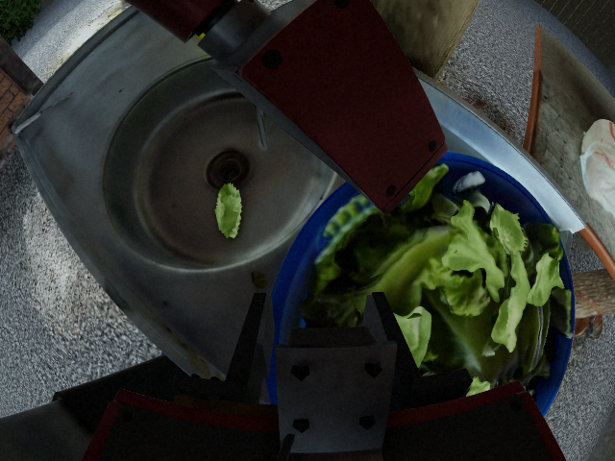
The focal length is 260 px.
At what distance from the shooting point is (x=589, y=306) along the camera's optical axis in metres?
0.648

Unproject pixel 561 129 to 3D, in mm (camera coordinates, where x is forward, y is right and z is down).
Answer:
(431, 671, -268)

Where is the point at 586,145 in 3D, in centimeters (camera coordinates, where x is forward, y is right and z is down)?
(37.7, 71.3, -21.7)

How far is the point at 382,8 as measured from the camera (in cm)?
26.2

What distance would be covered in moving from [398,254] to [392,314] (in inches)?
3.82

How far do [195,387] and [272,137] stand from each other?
0.445m

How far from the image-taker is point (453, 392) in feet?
0.253

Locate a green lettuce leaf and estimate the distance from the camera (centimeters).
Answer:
(473,250), 17.7 centimeters

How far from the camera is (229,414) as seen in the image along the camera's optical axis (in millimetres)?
65

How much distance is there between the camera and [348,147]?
0.083 meters

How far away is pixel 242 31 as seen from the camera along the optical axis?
0.297ft

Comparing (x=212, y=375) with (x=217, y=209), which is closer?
(x=212, y=375)

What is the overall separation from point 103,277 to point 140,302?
6.3 centimetres

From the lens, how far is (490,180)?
20.3 centimetres

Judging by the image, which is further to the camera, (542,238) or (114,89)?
(114,89)

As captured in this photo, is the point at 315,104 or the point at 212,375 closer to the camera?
the point at 315,104

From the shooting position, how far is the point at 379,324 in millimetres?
116

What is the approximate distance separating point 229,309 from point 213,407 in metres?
0.227
